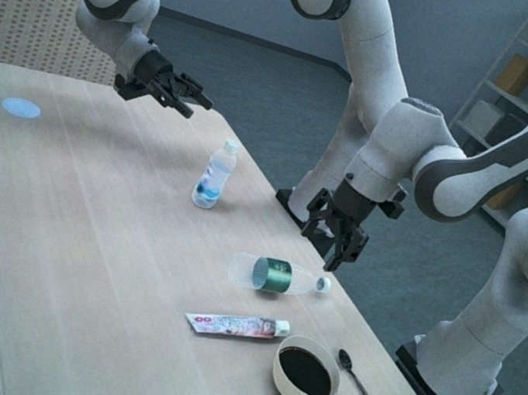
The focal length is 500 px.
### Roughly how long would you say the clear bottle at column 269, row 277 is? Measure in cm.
Roughly 20.8 centimetres at its longest.

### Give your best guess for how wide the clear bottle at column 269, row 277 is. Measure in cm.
I'd estimate 6.3 centimetres.

